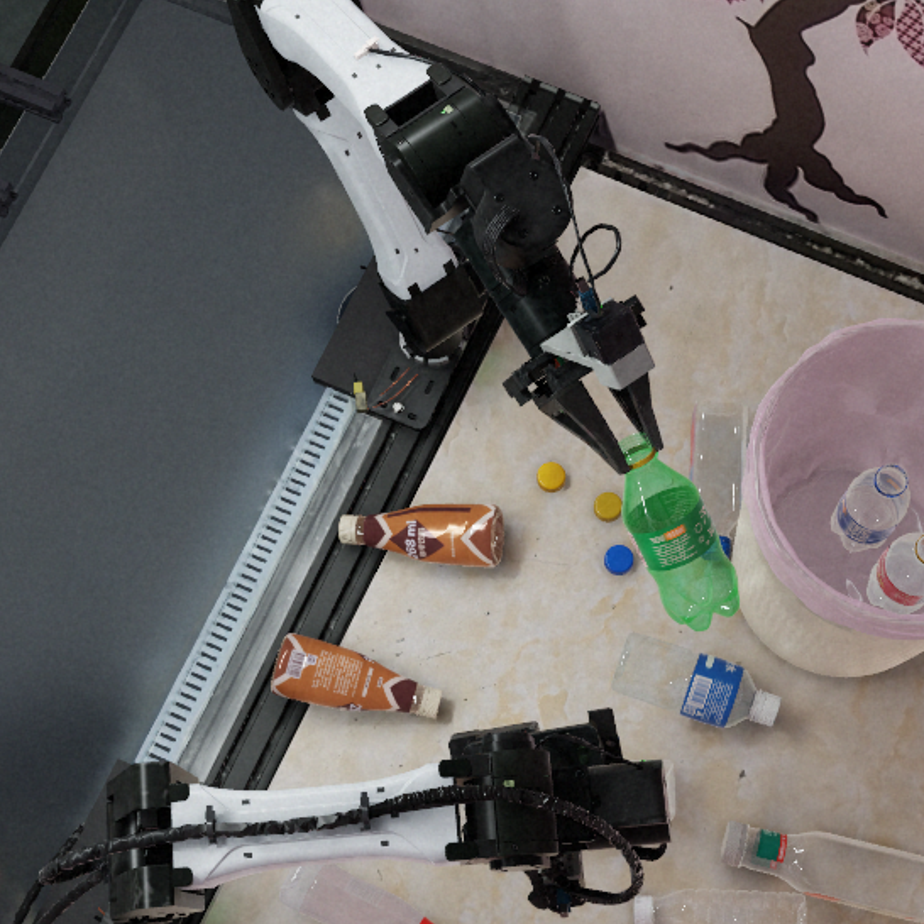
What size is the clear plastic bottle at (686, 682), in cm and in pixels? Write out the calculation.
Real size ≈ 14.4 cm
Edges: (617, 659), (762, 707)
Size in the image = √((762 - 617)² + (707 - 659)²) = 153 px
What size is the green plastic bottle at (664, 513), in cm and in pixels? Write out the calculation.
Real size ≈ 14.8 cm
Edges: (627, 436), (712, 614)
Size in the image = √((712 - 627)² + (614 - 436)²) = 197 px
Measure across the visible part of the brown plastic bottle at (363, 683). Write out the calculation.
Real size ≈ 14.7 cm
Edges: (275, 661), (427, 699)
Size in the image = √((427 - 275)² + (699 - 661)²) = 157 px
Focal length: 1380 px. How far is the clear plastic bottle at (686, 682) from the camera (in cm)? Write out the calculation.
Depth = focal length × real size / size in the image = 1380 × 14.4 / 153 = 129.9 cm
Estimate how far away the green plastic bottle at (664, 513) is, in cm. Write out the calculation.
Depth = focal length × real size / size in the image = 1380 × 14.8 / 197 = 103.7 cm
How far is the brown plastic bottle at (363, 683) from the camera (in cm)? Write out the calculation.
Depth = focal length × real size / size in the image = 1380 × 14.7 / 157 = 129.2 cm
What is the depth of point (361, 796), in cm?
86.5
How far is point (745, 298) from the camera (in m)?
1.45
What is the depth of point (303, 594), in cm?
138.0
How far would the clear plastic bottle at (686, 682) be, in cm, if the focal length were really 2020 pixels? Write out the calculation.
Depth = focal length × real size / size in the image = 2020 × 14.4 / 153 = 190.1 cm
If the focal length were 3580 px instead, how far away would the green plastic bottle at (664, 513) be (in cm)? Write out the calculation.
Depth = focal length × real size / size in the image = 3580 × 14.8 / 197 = 269.0 cm
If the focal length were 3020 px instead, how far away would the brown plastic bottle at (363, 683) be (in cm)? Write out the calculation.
Depth = focal length × real size / size in the image = 3020 × 14.7 / 157 = 282.8 cm
